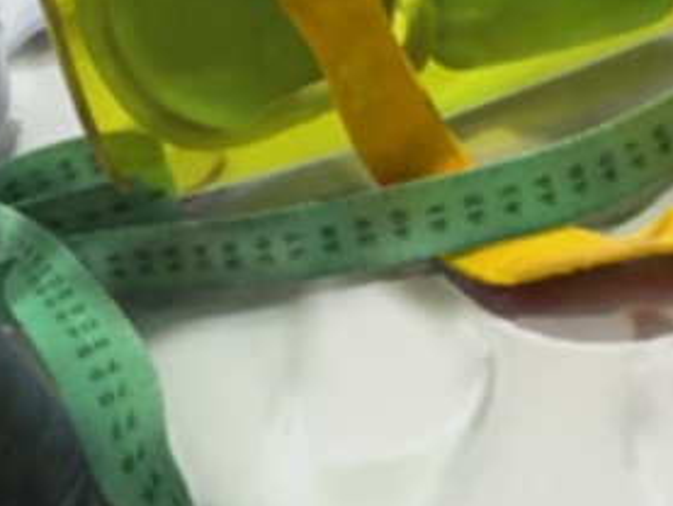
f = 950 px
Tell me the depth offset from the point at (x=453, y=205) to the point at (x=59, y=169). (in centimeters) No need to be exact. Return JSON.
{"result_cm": 10}
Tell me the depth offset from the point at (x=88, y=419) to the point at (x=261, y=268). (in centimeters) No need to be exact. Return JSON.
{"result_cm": 5}
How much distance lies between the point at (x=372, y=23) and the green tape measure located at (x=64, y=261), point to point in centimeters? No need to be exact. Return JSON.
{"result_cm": 10}
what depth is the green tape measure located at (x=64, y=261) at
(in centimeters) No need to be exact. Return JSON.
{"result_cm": 28}
